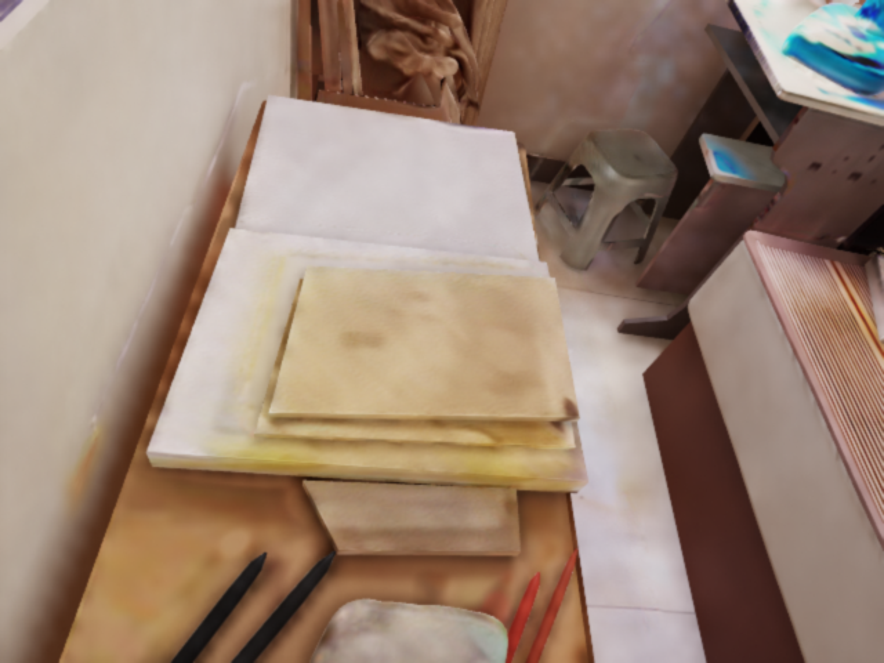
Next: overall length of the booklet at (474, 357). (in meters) 0.211
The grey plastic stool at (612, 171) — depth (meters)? 1.414
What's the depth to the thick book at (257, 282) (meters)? 0.429
